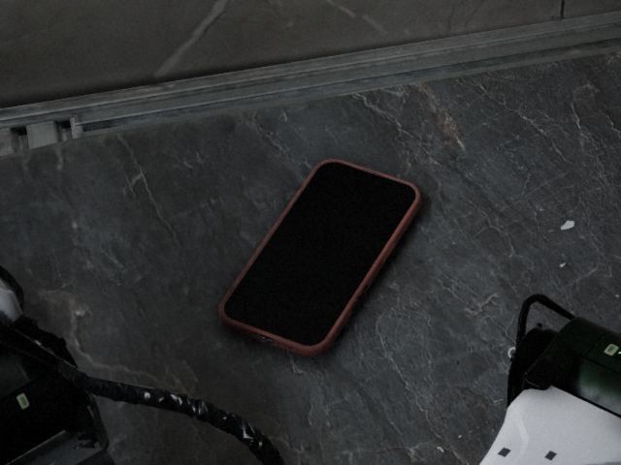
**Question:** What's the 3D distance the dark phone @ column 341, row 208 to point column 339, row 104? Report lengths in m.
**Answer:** 0.11 m

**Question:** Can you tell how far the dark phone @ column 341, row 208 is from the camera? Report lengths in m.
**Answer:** 1.36 m

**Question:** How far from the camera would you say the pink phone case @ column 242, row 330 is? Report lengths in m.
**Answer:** 1.31 m

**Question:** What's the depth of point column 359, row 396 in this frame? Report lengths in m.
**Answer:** 1.28 m

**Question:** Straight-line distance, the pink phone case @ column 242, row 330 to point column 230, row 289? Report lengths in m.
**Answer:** 0.03 m

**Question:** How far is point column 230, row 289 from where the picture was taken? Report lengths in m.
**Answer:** 1.32 m

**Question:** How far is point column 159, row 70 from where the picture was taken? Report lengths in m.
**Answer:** 1.52 m

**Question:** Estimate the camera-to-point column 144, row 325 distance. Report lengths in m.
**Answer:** 1.32 m

